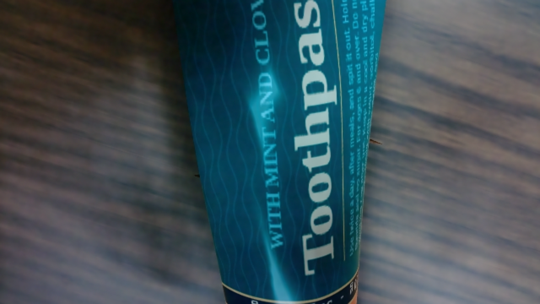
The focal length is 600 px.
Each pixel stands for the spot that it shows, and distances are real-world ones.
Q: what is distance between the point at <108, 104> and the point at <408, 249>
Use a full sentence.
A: Going straight from the point at <108, 104> to the point at <408, 249> covers 5.9 centimetres.
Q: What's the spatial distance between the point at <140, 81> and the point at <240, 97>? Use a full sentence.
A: distance from the point at <140, 81> to the point at <240, 97> is roughly 2.5 centimetres
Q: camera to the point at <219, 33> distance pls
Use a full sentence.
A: The photo places the point at <219, 33> at a depth of 7.8 centimetres.
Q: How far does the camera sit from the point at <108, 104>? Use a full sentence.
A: The distance from the camera to the point at <108, 104> comes out to 10.0 centimetres.
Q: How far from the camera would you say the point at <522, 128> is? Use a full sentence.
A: From the viewpoint of this photo, the point at <522, 128> is 10.1 centimetres away.
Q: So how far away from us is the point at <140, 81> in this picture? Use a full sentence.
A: From the viewpoint of this photo, the point at <140, 81> is 9.8 centimetres away.
